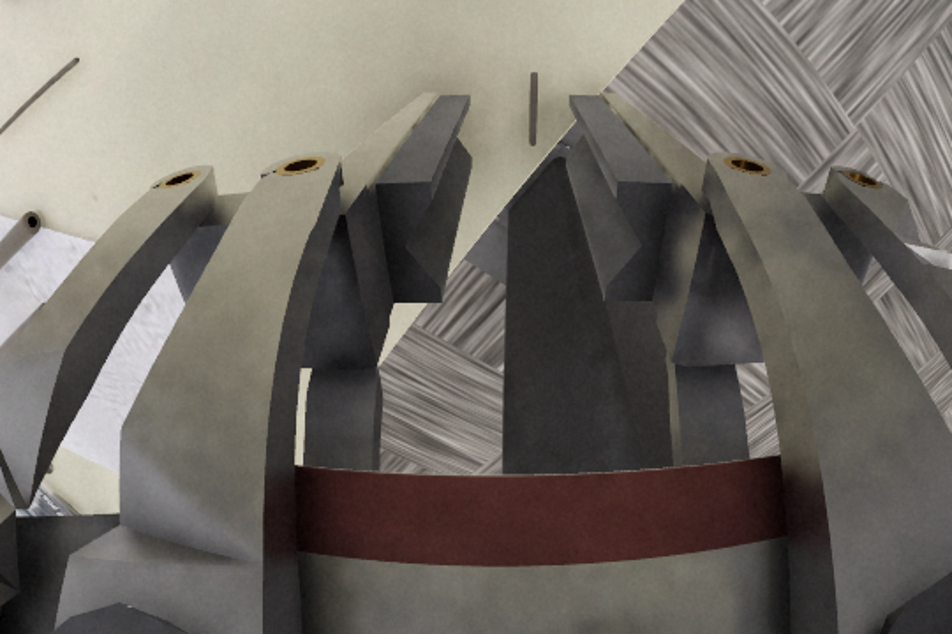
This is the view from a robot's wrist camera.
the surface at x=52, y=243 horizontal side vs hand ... Left.
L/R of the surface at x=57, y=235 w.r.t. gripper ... Left.
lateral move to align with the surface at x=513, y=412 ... 7 mm to the left.
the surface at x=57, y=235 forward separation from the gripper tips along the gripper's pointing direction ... 13 mm.
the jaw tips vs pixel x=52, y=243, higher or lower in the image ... Higher.
